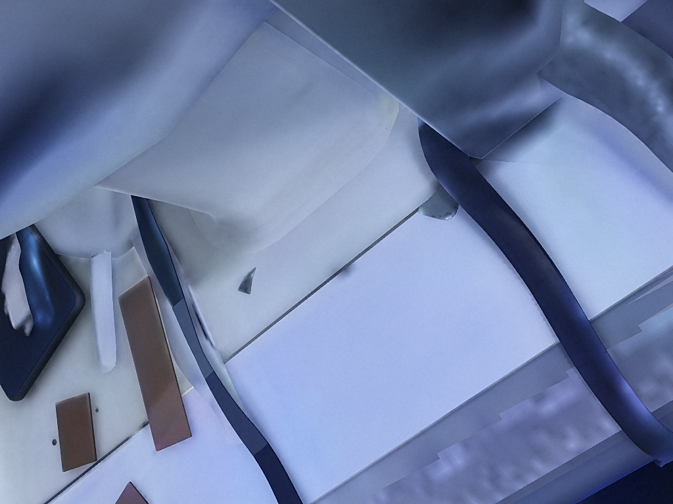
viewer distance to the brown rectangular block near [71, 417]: 39 centimetres.
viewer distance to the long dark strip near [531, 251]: 27 centimetres.
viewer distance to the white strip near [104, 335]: 38 centimetres.
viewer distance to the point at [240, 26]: 23 centimetres.
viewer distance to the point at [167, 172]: 29 centimetres.
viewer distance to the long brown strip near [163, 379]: 36 centimetres.
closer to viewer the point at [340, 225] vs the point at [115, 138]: The point at [115, 138].
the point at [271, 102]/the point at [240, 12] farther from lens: The point at [271, 102].
